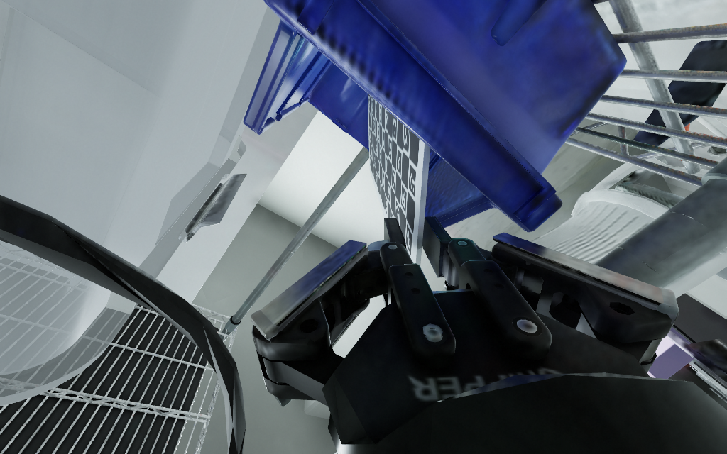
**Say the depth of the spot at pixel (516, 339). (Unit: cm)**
Approx. 7.0 centimetres.

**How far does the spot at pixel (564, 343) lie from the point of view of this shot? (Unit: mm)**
Approx. 76 millimetres.

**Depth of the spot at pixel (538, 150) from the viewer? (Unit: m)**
Approx. 0.121 metres.

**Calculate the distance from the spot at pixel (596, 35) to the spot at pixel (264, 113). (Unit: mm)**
Approx. 153 millimetres.

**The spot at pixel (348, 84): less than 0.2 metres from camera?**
Nope.

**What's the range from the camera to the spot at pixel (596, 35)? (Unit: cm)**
Approx. 10.7 centimetres.

